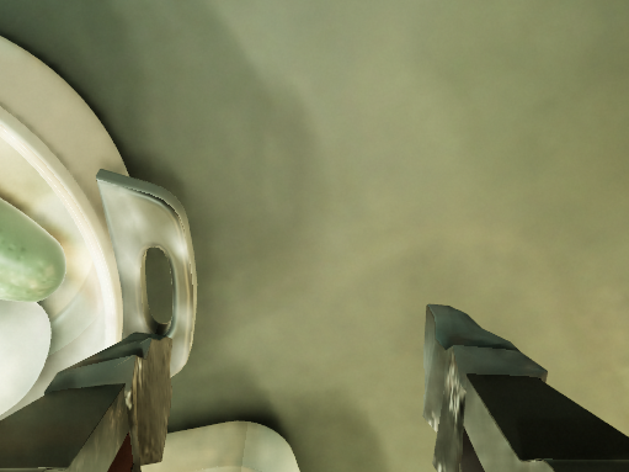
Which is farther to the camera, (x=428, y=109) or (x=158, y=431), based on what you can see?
(x=428, y=109)

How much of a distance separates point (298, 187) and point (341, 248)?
0.021 m

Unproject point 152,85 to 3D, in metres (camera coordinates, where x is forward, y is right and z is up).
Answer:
(0.251, -0.040, 0.037)

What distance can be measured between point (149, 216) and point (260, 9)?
0.193 ft

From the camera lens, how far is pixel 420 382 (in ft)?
0.948

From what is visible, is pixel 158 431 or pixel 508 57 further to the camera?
pixel 508 57

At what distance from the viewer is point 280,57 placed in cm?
24.7

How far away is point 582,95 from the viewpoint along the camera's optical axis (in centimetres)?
24.9

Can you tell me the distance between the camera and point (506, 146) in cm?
25.6

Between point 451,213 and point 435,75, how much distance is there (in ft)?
0.123

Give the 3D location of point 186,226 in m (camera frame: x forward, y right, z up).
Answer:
(0.225, -0.028, 0.002)

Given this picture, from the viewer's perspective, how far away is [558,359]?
0.284 m

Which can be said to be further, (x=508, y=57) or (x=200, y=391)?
(x=200, y=391)

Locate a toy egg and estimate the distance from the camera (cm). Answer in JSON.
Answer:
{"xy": [1, 355], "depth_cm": 25.1}

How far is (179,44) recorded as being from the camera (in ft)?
0.809

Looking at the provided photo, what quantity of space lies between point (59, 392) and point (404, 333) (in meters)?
0.143

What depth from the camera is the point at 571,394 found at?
0.289m

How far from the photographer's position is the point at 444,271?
272 mm
